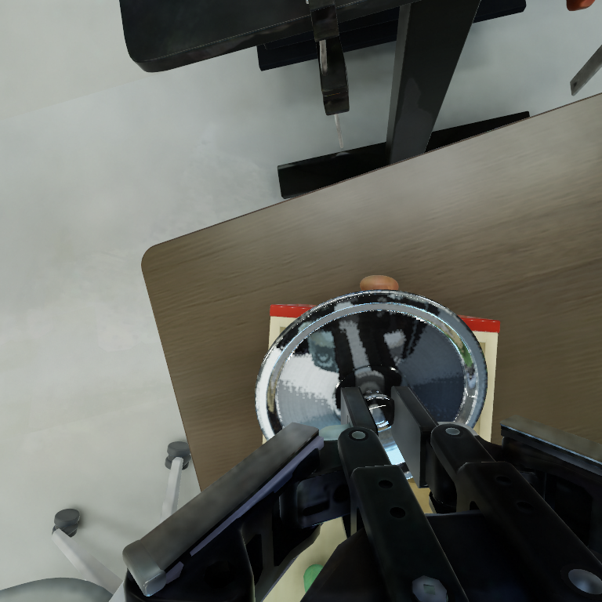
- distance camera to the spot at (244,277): 31.8 centimeters
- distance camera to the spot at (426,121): 71.7 centimeters
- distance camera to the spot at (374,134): 100.2 centimeters
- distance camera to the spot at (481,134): 28.9 centimeters
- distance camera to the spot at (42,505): 114.7 centimeters
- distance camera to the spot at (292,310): 21.3 centimeters
